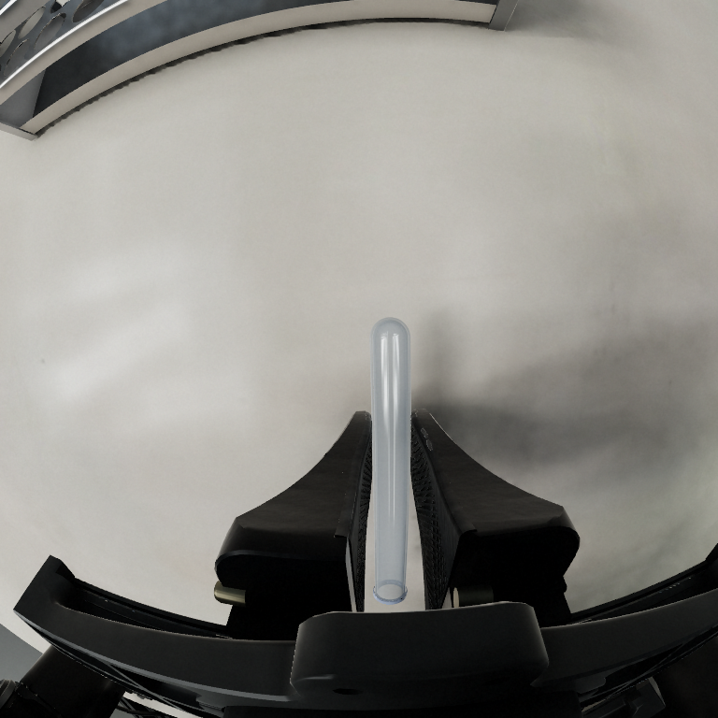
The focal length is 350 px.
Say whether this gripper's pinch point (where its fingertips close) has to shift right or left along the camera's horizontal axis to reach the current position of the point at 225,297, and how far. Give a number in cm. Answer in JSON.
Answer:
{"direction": "left", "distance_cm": 6.3}

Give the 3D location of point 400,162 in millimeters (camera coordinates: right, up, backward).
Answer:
(16, 74, -117)

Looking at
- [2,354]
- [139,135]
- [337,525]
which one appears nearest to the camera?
[337,525]

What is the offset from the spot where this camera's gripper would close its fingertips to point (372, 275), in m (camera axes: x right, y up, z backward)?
(-0.006, 0.055, -0.008)

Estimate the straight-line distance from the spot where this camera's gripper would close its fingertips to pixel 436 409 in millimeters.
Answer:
25

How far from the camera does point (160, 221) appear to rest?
12.5 cm

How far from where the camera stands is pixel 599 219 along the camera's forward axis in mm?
115

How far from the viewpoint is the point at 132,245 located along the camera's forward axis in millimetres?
128

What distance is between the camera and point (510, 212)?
0.118m

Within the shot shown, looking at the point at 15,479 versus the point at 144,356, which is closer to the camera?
the point at 144,356

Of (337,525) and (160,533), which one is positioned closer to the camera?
(337,525)

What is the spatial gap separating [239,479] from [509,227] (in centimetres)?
15.2

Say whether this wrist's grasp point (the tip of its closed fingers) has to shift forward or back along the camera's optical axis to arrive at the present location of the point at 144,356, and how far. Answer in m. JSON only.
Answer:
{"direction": "forward", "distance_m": 0.019}

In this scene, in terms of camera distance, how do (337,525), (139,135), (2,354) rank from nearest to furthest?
(337,525)
(139,135)
(2,354)

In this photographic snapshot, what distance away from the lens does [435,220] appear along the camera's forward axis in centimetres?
12.0

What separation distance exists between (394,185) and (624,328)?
11.4 cm

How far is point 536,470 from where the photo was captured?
0.135 metres

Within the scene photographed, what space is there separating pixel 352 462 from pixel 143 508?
0.144m

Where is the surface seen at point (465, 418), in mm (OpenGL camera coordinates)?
(42, -23, -132)

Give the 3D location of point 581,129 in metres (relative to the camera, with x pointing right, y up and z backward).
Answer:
(0.096, 0.100, -0.108)

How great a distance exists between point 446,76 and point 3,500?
41.0 centimetres

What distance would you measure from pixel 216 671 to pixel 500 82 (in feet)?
0.617

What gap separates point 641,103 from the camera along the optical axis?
10.1 cm

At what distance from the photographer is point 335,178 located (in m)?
0.120

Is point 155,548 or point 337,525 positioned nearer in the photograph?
point 337,525

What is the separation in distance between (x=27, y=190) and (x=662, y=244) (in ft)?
1.114

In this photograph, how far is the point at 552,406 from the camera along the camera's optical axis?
0.426 feet
